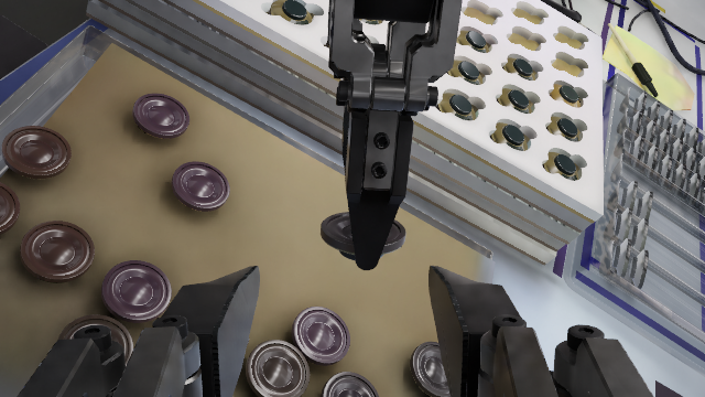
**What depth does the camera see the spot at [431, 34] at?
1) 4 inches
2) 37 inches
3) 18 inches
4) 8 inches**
4)

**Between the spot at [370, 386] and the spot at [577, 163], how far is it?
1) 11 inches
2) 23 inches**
1)

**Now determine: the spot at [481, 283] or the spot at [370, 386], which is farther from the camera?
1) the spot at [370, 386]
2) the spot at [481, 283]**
1)

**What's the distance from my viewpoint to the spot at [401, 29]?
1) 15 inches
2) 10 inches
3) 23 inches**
2)

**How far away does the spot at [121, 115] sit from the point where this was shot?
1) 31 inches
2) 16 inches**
2)

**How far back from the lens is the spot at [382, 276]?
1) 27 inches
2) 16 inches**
2)

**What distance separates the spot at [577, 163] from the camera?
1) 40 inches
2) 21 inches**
2)

